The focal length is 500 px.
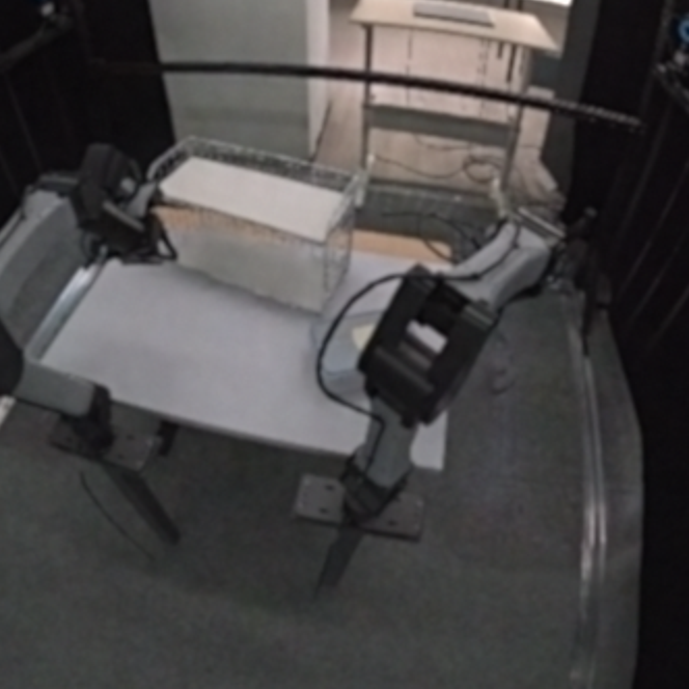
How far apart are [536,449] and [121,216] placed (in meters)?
1.439

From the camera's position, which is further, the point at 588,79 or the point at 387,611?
the point at 588,79

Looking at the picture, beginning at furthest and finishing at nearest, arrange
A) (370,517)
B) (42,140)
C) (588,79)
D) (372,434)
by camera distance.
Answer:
(42,140)
(588,79)
(370,517)
(372,434)

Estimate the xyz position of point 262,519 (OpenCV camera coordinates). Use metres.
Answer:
(-0.220, 0.511, 1.378)

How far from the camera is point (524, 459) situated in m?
1.550

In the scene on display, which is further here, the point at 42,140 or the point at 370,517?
the point at 42,140

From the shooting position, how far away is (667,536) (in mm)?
1033

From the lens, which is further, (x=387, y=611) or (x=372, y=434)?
(x=387, y=611)

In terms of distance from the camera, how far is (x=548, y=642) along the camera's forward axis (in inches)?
46.84

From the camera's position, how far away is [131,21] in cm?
142.4

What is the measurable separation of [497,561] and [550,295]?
113.8 cm

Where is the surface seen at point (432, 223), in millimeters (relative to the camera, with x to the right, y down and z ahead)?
(421, -550, 2258)

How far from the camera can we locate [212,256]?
1092 millimetres

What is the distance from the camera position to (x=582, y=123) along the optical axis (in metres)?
1.540

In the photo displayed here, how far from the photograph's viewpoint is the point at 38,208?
0.498 m

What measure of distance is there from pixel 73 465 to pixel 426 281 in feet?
4.630

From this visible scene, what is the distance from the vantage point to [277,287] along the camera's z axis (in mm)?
1044

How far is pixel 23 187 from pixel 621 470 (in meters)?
2.350

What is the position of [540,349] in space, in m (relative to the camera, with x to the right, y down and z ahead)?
(0.757, 0.033, 1.832)

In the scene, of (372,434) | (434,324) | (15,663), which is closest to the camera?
(434,324)

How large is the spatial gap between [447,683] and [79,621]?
1.006 meters

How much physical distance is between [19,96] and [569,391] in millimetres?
2246

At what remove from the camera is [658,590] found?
39.02 inches
